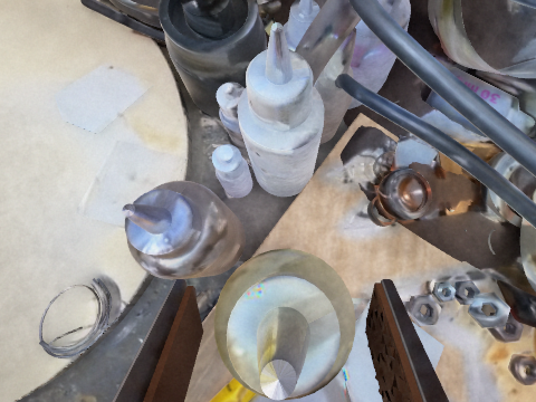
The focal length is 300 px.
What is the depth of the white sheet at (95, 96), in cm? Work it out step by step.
True size ≈ 5.8 cm
Opposite edges: (67, 122), (123, 72)
Size in pixels = sqrt((123 - 67)^2 + (122 - 72)^2) = 75 px
Distance from the camera = focal length * true size / size in pixels = 300 * 5.8 / 75 = 23.2 cm
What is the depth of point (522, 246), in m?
0.179
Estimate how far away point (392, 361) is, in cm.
8.5
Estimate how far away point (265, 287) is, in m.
0.078
